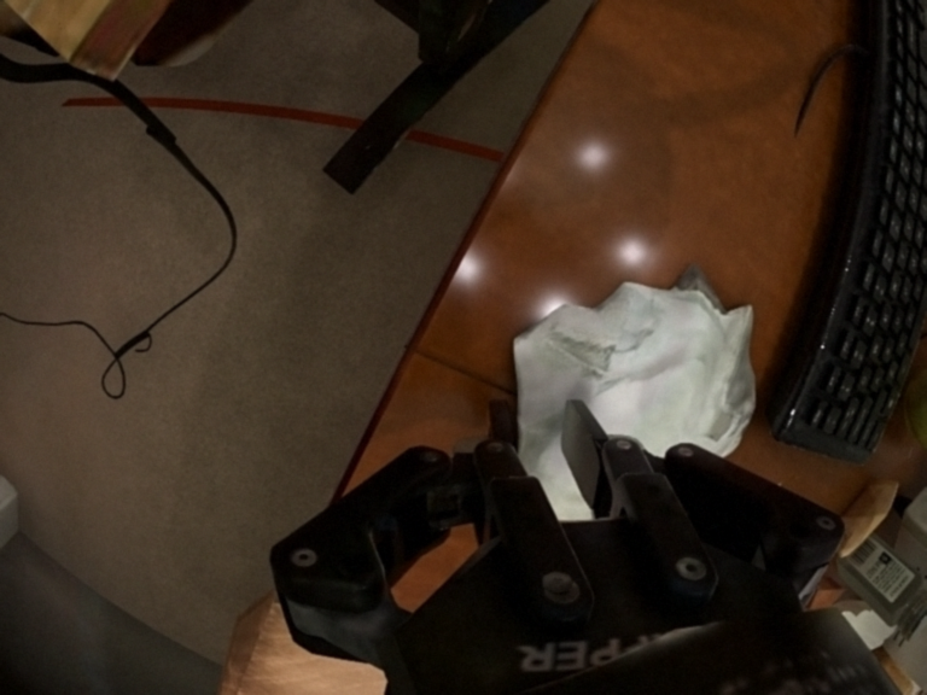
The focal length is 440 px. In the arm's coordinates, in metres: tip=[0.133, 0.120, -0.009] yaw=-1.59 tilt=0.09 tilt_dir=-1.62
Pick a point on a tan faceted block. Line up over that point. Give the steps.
Tan faceted block: pixel (875, 496)
Where the gripper would land: (528, 411)
Gap right in the image: about 0.288 m
Gap up in the image: about -0.087 m
Image right, in the arm's axes = (cos(yaw), sin(yaw)) = (cos(-1.59), sin(-1.59)) = (-0.019, -1.000)
Image up, in the arm's axes = (-sin(yaw), cos(yaw)) = (1.000, -0.019)
Move = gap right * image right + gap up * image up = 0.288 * (-0.019, -1.000) + (-0.087) * (1.000, -0.019) = (-0.092, -0.286) m
New position = tip + move = (0.133, 0.120) + (-0.092, -0.286) = (0.041, -0.166) m
Length of the move = sqrt((-0.092)^2 + (-0.286)^2) = 0.300 m
Lined up before moving (within 0.02 m)? 0.300 >= 0.02, so no
